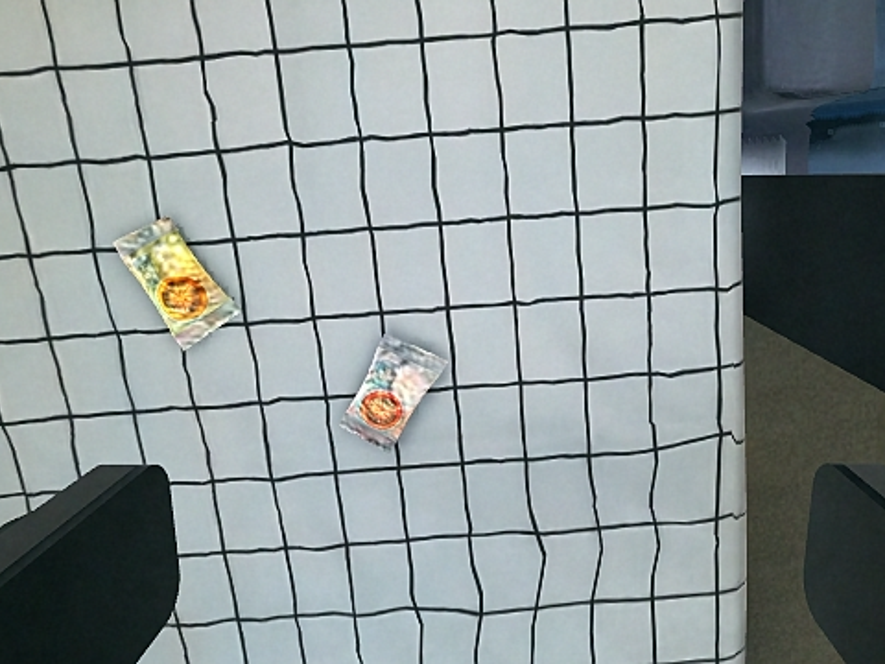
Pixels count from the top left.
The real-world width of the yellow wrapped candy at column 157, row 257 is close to 1.3 in.
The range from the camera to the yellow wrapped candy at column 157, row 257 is 14.4 in.
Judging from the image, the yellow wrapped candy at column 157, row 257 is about 2.6 in long.
